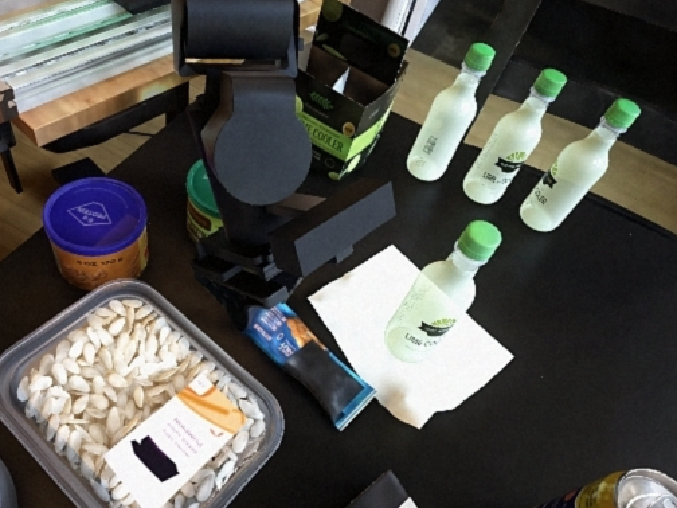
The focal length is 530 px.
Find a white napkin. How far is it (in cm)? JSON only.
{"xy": [425, 383], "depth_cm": 47.9}
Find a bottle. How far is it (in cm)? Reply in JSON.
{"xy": [427, 301], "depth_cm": 42.0}
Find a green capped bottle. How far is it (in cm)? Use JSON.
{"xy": [584, 159], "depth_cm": 54.6}
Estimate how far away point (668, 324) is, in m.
0.573
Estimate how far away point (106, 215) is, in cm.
46.4
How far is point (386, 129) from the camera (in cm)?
70.1
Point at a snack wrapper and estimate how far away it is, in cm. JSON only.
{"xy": [277, 331], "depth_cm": 48.0}
